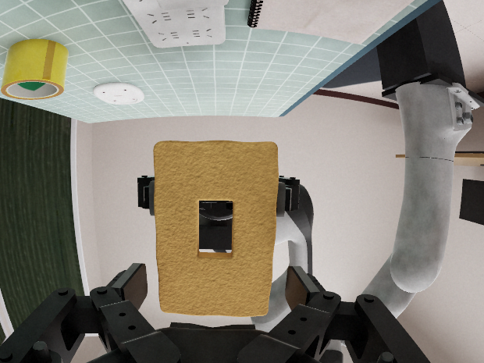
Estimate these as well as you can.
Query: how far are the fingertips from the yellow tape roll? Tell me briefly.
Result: My estimate: 12.6 in.
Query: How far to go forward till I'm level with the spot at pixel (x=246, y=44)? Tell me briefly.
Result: About 7.9 in.
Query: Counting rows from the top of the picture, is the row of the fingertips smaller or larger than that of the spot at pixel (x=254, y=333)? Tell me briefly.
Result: The row number is smaller for the fingertips.
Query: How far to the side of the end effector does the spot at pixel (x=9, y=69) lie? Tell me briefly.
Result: 10.6 in left, roughly.
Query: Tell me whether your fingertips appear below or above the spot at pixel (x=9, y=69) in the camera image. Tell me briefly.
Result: In the camera image, the fingertips are below the spot at pixel (x=9, y=69).
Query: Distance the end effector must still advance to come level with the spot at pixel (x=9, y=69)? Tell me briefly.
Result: Looks like 3.5 in.
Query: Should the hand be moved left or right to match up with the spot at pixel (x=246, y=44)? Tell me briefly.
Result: Right, that's it.
